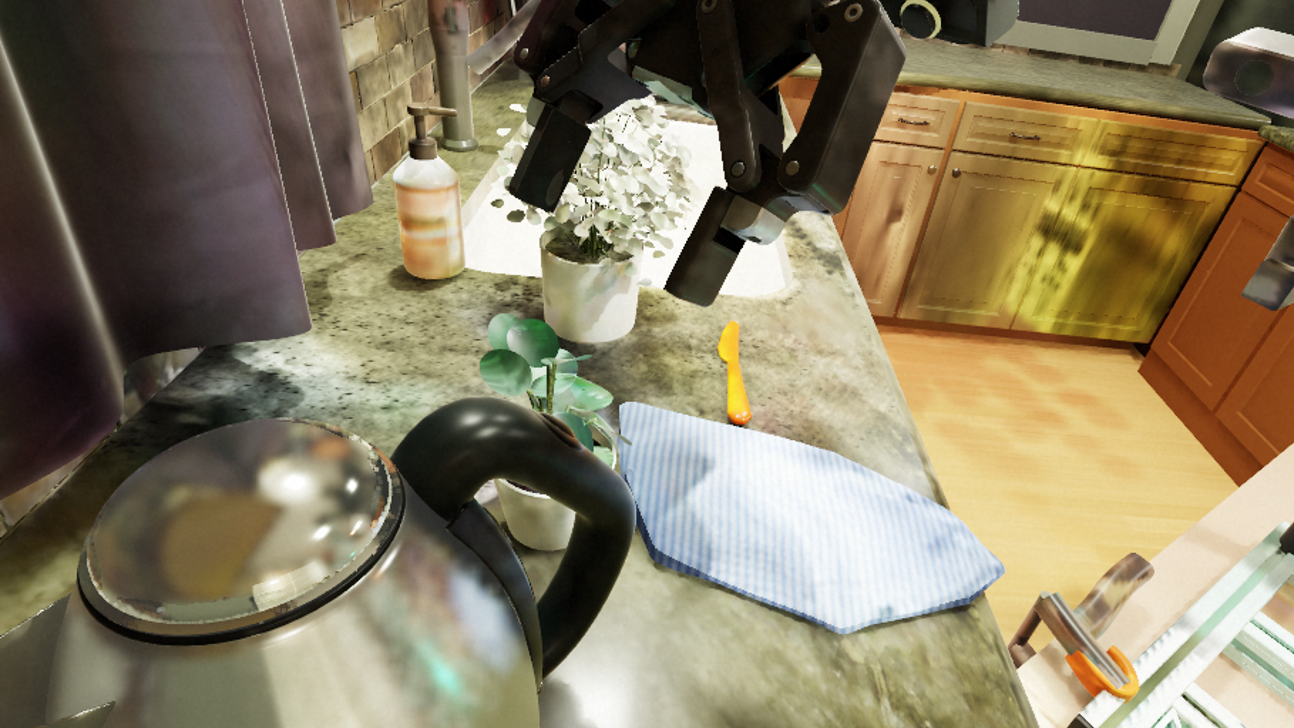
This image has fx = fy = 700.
Physically, the soap bottle at <423, 247> is about 12.3 cm in length.
From the small green potted plant at <553, 378> to the light blue cloth at <792, 497> it is 21.2 cm.
In this image, the depth of the bushy potted plant at <580, 275> is roughly 63.5 cm.
